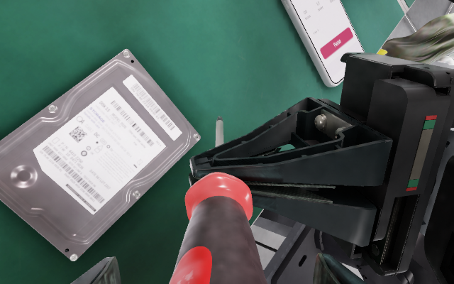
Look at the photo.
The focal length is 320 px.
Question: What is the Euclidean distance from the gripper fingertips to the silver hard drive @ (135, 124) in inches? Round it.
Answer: 8

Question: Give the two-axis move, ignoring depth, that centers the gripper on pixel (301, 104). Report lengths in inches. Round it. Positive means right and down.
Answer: (+2, -1)

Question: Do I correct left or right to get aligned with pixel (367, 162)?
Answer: right

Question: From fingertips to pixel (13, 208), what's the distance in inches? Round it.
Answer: 8

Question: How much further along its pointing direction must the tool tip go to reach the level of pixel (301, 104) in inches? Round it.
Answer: 4

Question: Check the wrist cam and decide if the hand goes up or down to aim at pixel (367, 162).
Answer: up

